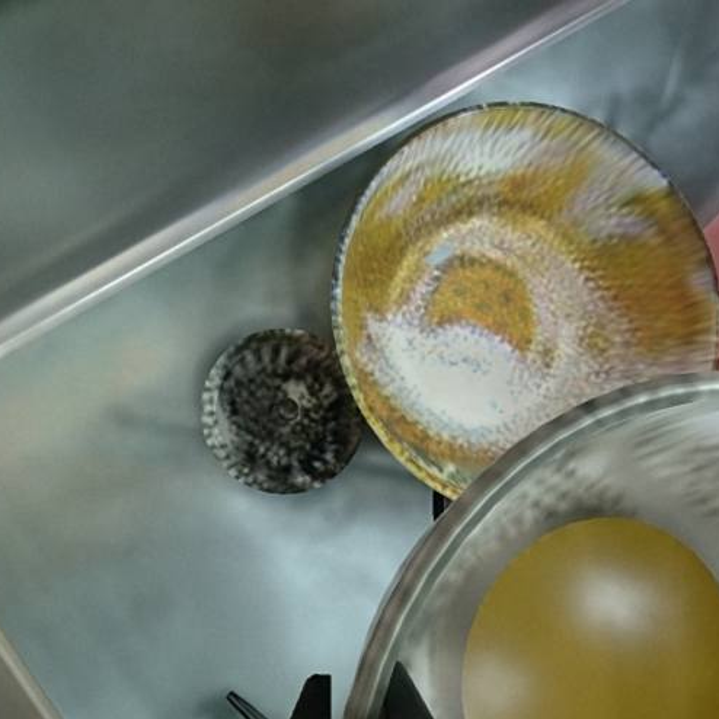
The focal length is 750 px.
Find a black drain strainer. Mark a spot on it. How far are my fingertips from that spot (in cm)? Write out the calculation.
Where the fingertips would meet: pixel (353, 695), depth ≈ 10.8 cm
Black drain strainer: pixel (281, 389), depth ≈ 33.1 cm
Forward = object depth − fingertip depth = 33.1 − 10.8 = 22.3 cm
Right of the fingertips ≈ -2.5 cm
Down from the fingertips ≈ -5.3 cm
Total distance = √(forward² + right² + down²) = √(22.3² + (-2.5)² + (-5.3)²) = 23.1 cm
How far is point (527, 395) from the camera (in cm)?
35.8
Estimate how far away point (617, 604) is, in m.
0.14
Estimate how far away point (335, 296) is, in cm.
28.6
